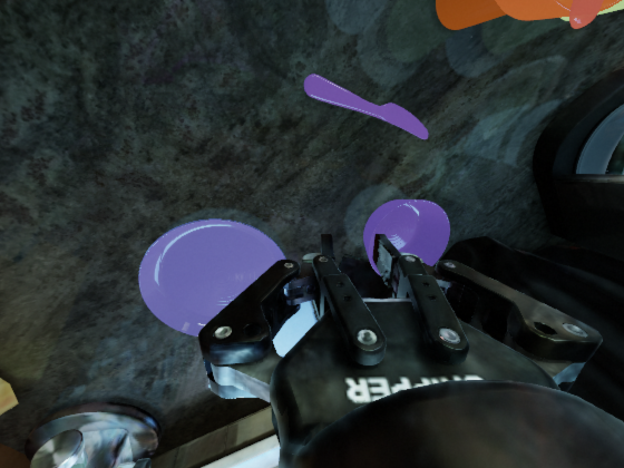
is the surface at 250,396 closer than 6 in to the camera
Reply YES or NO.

YES

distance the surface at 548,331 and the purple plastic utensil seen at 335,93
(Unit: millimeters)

Roughly 268 mm.

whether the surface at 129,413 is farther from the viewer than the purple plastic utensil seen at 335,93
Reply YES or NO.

YES

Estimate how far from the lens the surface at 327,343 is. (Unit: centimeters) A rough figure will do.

8 cm.

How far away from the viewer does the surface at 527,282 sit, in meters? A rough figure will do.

It's about 0.39 m away.

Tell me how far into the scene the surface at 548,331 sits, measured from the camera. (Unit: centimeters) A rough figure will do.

8 cm.

